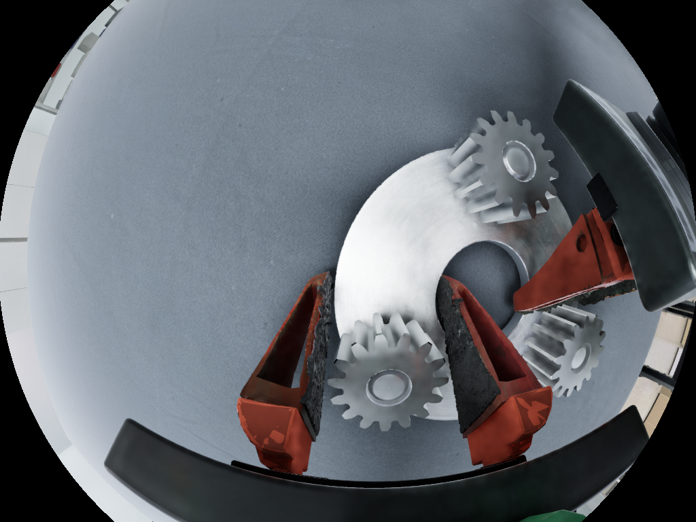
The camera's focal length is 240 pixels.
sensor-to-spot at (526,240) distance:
9.2 centimetres
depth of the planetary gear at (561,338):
7.0 centimetres
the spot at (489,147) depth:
6.6 centimetres
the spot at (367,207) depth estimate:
9.7 centimetres
